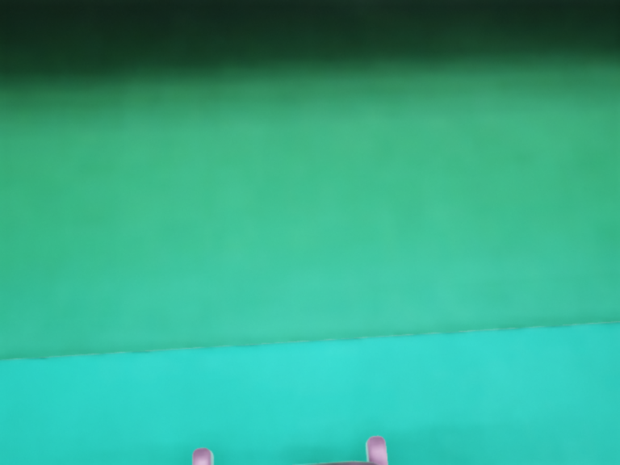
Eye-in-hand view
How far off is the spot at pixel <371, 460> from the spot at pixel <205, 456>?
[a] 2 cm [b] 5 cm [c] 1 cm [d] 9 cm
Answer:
a
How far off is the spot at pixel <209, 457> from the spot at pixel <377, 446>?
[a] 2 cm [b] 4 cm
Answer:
a
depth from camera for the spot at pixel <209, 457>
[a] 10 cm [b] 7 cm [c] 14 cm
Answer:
a
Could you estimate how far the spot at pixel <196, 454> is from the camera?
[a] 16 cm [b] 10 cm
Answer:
b
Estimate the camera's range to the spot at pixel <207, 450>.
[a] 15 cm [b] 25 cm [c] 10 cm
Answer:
c
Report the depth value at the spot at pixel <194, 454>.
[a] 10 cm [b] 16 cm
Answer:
a
